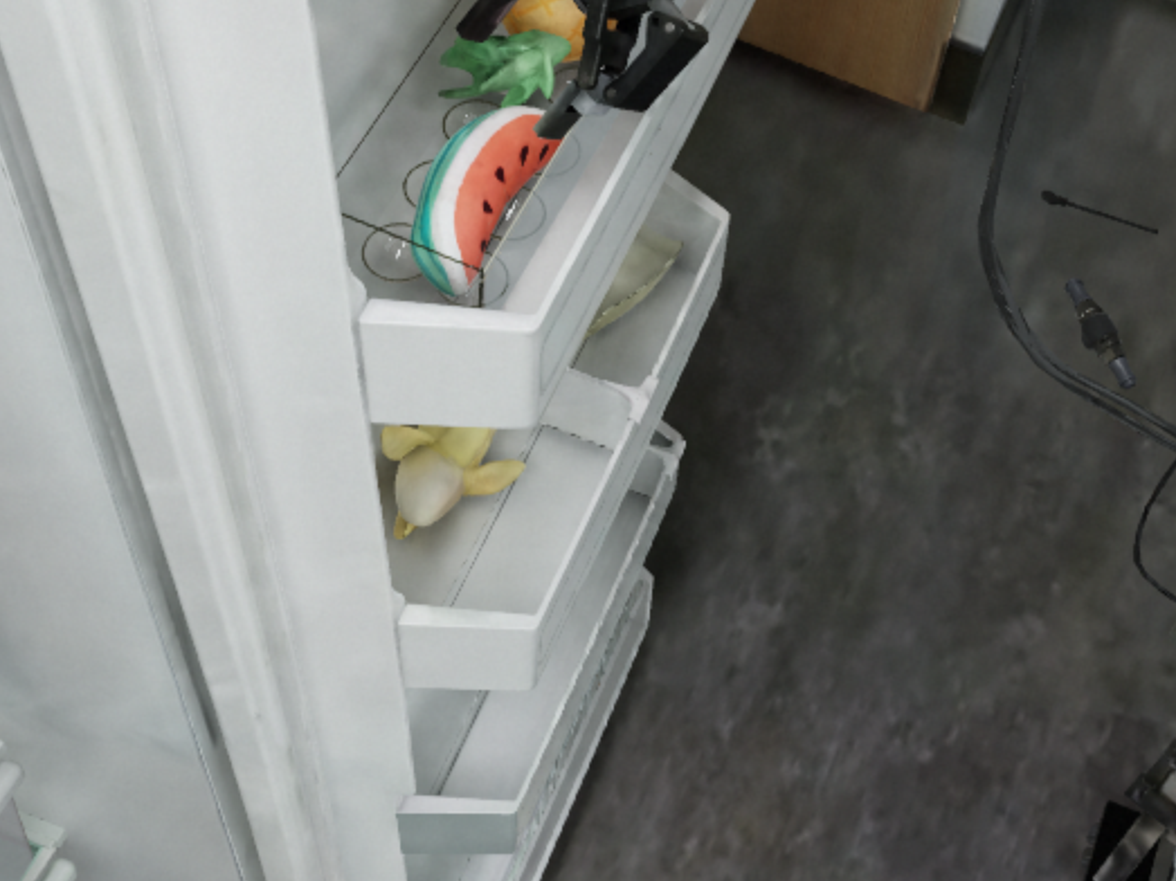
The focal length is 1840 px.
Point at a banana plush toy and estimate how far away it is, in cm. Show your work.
Location: (430, 491)
Edges: (396, 482), (523, 464)
Span in the image = √((523 − 396)² + (482 − 464)²) = 128 px
Actual span ≈ 9.4 cm
Distance from the camera = focal length × actual span ÷ span in the image = 1840 × 9.4 ÷ 128 = 135.1 cm
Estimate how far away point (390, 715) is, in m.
1.294
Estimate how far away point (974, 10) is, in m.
2.681
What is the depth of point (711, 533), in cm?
235.1
